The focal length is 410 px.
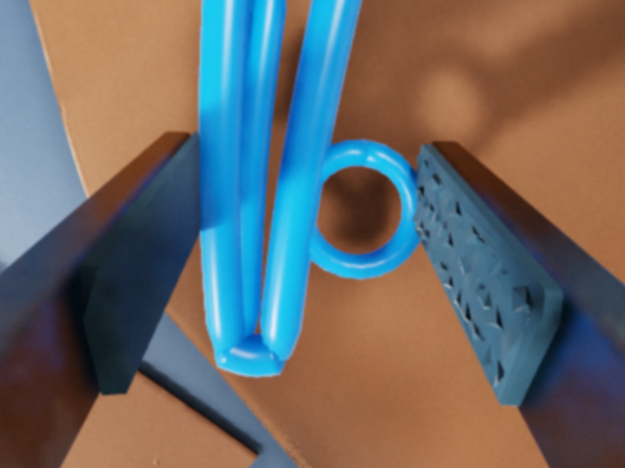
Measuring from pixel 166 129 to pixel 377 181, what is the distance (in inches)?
2.54

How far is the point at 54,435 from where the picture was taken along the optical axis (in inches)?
1.66

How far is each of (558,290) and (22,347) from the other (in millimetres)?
54

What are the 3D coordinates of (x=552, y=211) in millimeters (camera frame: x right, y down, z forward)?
(71, -7, 128)

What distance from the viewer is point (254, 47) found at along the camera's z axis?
0.267 ft

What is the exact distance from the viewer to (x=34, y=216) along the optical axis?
0.125 m

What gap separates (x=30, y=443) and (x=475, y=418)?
0.142 meters

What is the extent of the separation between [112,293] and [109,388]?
0.043 ft

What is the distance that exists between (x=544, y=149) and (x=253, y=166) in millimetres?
88

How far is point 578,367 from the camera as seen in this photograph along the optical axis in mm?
44

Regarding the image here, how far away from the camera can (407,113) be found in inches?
4.69

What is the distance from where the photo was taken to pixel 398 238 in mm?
97

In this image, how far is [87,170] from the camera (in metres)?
0.117

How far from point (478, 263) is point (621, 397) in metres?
0.025

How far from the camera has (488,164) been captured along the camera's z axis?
12.4cm

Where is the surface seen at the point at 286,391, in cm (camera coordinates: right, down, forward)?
(-1.0, 5.2, 14.0)

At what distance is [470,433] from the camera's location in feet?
0.489

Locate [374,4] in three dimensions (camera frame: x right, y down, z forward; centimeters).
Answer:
(1.6, -6.4, 11.1)
